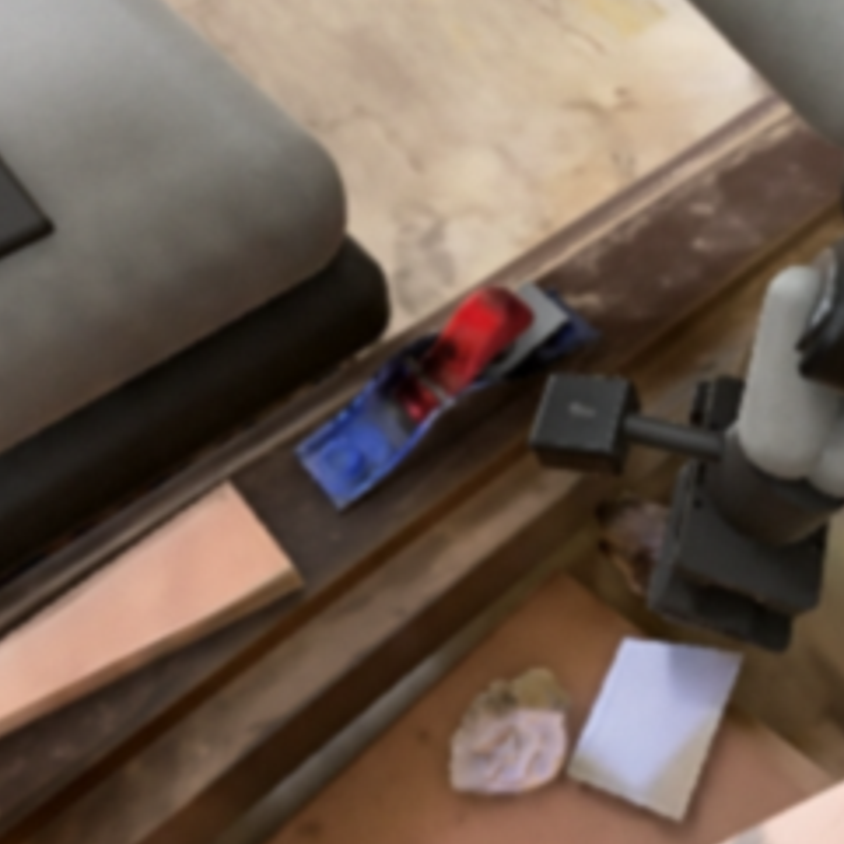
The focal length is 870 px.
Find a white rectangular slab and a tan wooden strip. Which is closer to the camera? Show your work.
White rectangular slab: at (653, 723), depth ~ 42.6 cm
Tan wooden strip: at (92, 628), depth ~ 37.6 cm
Depths: 37.6 < 42.6
Closer to the camera: tan wooden strip
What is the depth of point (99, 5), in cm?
48.2
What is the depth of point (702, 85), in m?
0.767
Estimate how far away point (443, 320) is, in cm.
52.4
